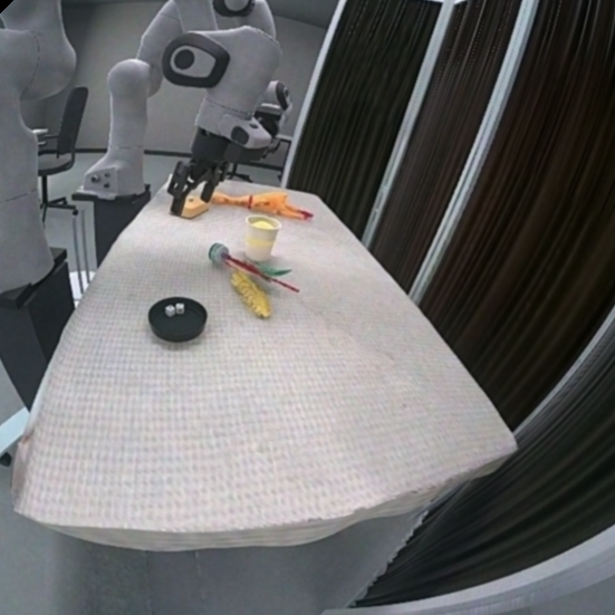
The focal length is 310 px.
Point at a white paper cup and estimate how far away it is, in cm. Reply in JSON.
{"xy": [272, 233], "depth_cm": 57.0}
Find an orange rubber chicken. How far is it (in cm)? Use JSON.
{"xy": [271, 204], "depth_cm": 84.9}
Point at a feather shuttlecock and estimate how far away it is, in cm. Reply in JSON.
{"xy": [240, 277], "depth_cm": 51.1}
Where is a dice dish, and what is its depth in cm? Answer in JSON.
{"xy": [198, 317], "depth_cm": 40.6}
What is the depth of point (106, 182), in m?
0.64
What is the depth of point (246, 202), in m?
0.84
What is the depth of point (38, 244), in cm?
32.0
